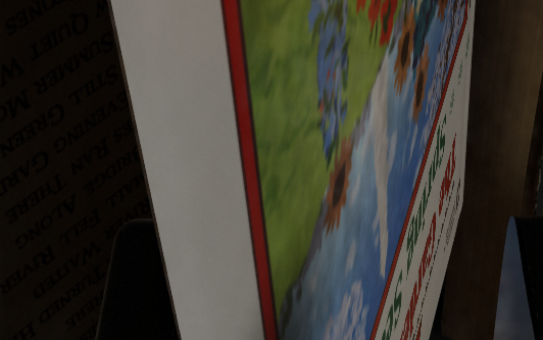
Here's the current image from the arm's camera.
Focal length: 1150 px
Depth of pixel [201, 99] from the viewer in centimeters? Number only.
7.0

Along the viewing direction, how far away is pixel [106, 210] in centimeters? Number only.
15.0

Tell me which of pixel [481, 208] and pixel [44, 307] sits nearer to the lens.
pixel [44, 307]

What distance separates pixel [0, 272] from the camera in centimeters? Number only.
13.9

how far away is pixel [106, 210] from pixel [0, 272]
In centimeters, please. Number only.
1.7

I'm wondering how far pixel [481, 208] is from pixel [66, 265]. In centimeters, please. Number only.
13.7

What is the distance between the camera and pixel [66, 265] in centimeters? Number only.
14.8

